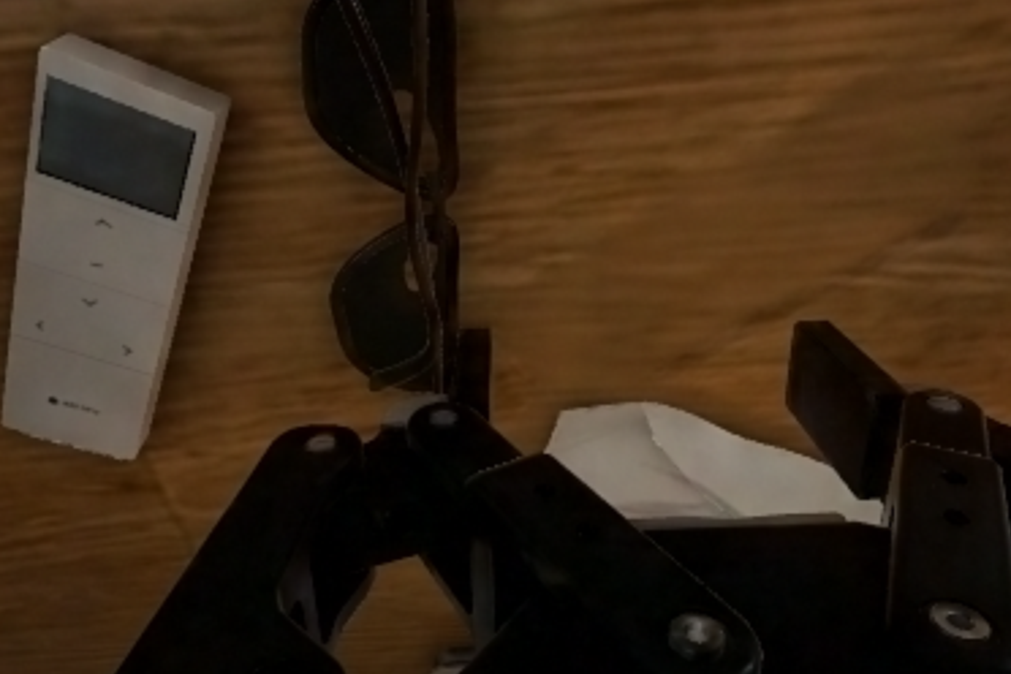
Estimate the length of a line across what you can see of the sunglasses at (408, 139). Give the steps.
Physical size ≈ 3.5 cm
Edge pixels: (326, 141), (456, 139)
Apparent size = √((456 - 326)² + (141 - 139)²) = 130 px
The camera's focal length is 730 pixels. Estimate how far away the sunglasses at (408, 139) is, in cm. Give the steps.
Depth = focal length × physical size / apparent size = 730 × 3.5 / 130 = 19.7 cm
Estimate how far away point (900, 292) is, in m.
0.235
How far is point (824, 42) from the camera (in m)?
0.190
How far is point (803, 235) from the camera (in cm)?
22.2
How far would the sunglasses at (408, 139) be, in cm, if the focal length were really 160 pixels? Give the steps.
Depth = focal length × physical size / apparent size = 160 × 3.5 / 130 = 4.3 cm
